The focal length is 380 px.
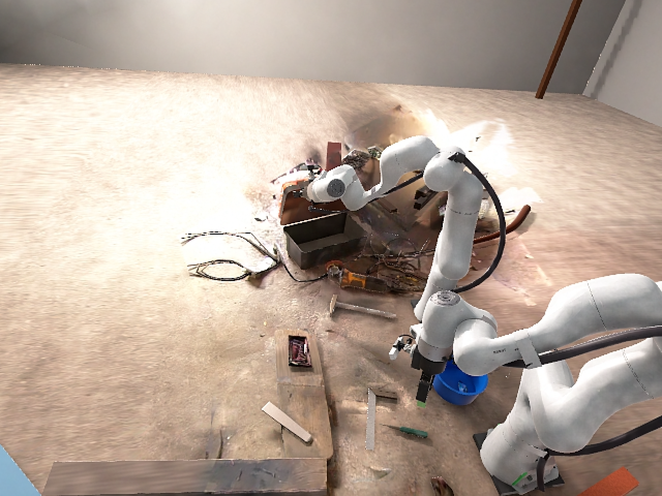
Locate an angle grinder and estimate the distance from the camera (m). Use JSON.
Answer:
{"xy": [379, 284], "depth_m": 1.685}

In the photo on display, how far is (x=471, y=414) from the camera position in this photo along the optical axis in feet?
4.181

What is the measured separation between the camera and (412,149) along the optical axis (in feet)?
4.093

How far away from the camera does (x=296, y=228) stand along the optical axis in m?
1.900

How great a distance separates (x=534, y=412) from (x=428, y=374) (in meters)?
0.256

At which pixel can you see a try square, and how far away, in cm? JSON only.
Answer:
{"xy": [370, 410], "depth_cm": 124.9}

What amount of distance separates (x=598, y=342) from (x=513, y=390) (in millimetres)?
713

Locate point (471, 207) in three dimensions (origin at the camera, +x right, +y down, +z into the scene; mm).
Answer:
(459, -134, 1253)

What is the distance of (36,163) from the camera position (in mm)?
2388

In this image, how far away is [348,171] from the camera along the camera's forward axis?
144.3cm

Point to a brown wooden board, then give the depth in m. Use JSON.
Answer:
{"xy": [303, 397], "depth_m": 1.229}

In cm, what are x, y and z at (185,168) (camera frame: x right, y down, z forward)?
(-95.5, -52.0, 251.2)

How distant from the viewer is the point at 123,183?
2.290m

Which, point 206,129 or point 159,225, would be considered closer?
point 159,225

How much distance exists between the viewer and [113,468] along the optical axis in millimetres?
965

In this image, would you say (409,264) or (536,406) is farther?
(409,264)

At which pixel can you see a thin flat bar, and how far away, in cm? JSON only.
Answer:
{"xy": [295, 429], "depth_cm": 113.7}

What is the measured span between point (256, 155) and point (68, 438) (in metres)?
2.088

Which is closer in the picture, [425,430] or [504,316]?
[425,430]

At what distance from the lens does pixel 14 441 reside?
1081 millimetres

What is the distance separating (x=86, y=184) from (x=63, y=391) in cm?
144.4
